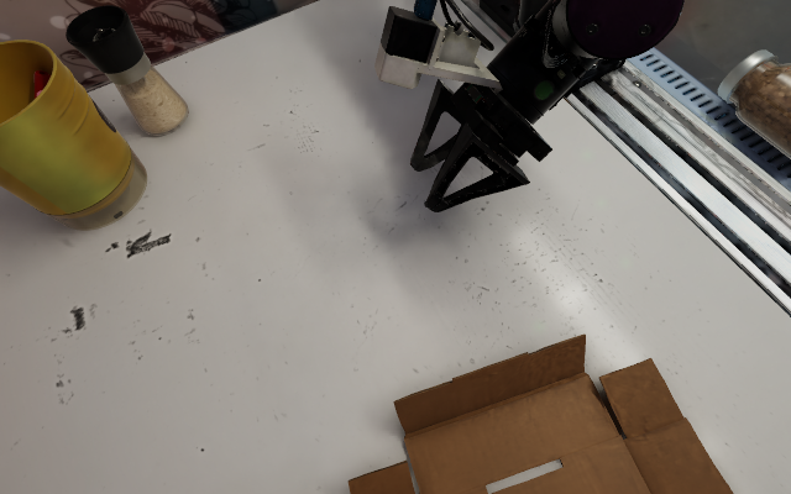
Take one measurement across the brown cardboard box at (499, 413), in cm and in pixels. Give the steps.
Actual size ~ 21.0 cm
Opposite edges: (397, 413), (681, 413)
Size in pixels = 681 - 397 = 284 px
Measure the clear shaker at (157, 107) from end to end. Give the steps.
Actual size ~ 6.9 cm
Opposite edges: (141, 77), (172, 132)
Size in pixels = sqrt((172 - 141)**2 + (132 - 77)**2) = 63 px
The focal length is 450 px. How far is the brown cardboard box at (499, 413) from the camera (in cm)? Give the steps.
Distance = focal length * actual size / size in pixels = 450 * 21.0 / 284 = 33.3 cm
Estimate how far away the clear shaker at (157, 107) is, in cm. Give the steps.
Distance = focal length * actual size / size in pixels = 450 * 6.9 / 63 = 49.3 cm
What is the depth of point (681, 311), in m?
0.384
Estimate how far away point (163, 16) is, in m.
0.644
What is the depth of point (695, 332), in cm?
37.4
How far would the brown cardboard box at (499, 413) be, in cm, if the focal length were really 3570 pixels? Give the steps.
Distance = focal length * actual size / size in pixels = 3570 * 21.0 / 284 = 264.0 cm
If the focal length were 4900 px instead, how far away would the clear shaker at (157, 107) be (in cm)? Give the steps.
Distance = focal length * actual size / size in pixels = 4900 * 6.9 / 63 = 536.7 cm
